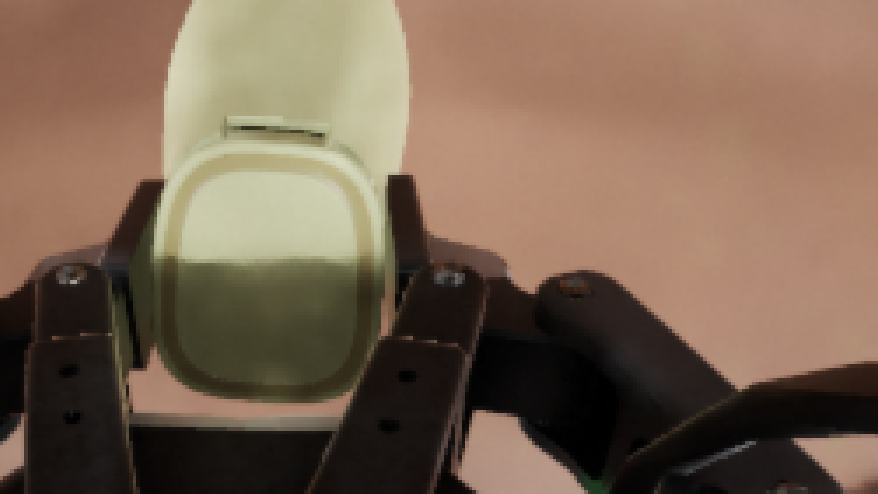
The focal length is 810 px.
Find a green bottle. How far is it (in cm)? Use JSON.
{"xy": [302, 296], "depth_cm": 13.4}
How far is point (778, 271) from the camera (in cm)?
43.3
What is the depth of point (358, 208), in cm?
13.2
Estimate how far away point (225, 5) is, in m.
0.20
